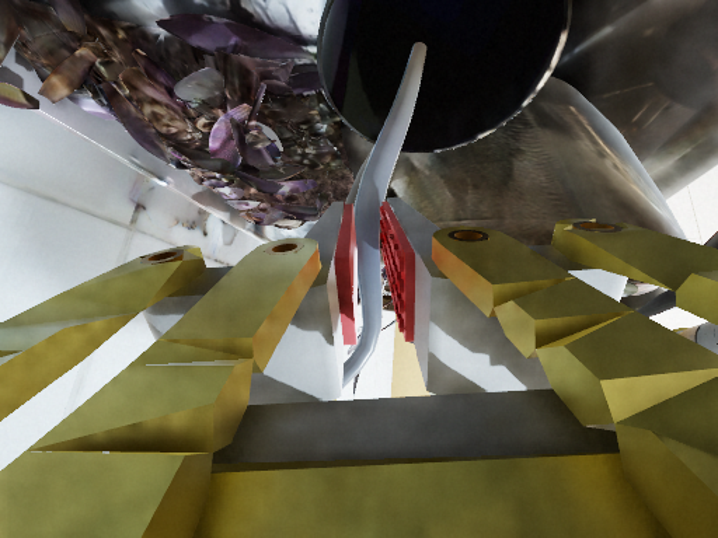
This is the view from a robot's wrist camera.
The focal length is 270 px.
Is the purple leaf seen at (219, 149) further away from the camera than the spot at (563, 154)? Write 1 for yes and 0 for no. 1
Is the spot at (334, 505) further away from the camera than the spot at (82, 129)? Write 1 for yes and 0 for no. 0
Is the spot at (557, 91) further away from the camera than the spot at (411, 255)? Write 1 for yes and 0 for no. 1
Is the spot at (35, 10) further away from the camera than the spot at (425, 192)? Write 1 for yes and 0 for no. 1
how far between the purple leaf seen at (219, 149) and the spot at (334, 505)
Answer in cm. Roughly is fine. ~28 centimetres
how far the spot at (425, 192) from the spot at (82, 129)
Answer in cm. Roughly is fine. Around 30 centimetres.
How distant is the spot at (563, 154) from the spot at (557, 91)? Answer in cm. Roughly is fine. It comes to 7 centimetres.
